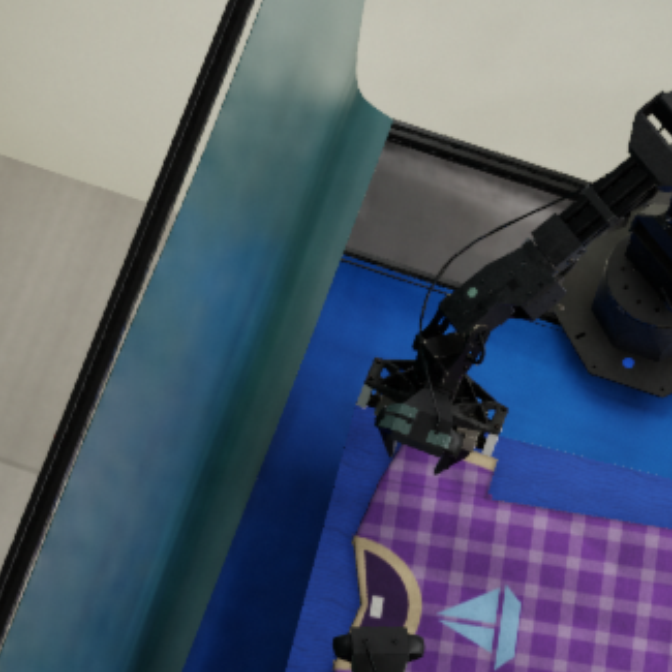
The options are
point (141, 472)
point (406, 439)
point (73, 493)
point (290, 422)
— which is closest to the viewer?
point (73, 493)

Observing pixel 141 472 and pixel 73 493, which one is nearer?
pixel 73 493

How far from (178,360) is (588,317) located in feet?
2.762

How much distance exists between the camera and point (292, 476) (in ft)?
14.849

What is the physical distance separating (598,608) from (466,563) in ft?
0.483

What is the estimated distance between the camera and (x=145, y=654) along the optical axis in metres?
4.372

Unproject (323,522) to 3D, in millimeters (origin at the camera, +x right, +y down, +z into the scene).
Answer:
(-13, 202, 4504)

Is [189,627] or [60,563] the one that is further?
[189,627]

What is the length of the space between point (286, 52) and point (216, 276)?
22.4 centimetres

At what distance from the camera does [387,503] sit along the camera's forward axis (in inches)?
173.59

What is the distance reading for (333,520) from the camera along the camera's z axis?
440.0 centimetres

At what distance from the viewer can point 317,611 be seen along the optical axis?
14.275 ft

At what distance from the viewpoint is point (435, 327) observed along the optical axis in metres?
4.279

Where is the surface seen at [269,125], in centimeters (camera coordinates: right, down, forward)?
(-6.4, -20.4, 401.1)

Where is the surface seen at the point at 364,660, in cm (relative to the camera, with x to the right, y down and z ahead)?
(2.9, 32.0, 410.1)

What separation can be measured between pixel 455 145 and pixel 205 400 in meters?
0.597

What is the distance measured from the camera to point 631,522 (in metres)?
4.428

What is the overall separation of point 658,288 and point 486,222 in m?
0.255

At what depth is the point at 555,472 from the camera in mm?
4447

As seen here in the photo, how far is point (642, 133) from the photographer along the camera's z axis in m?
4.230

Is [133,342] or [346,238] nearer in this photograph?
[133,342]

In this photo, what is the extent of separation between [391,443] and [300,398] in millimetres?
231

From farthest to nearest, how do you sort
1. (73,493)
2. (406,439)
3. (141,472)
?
(406,439) → (141,472) → (73,493)
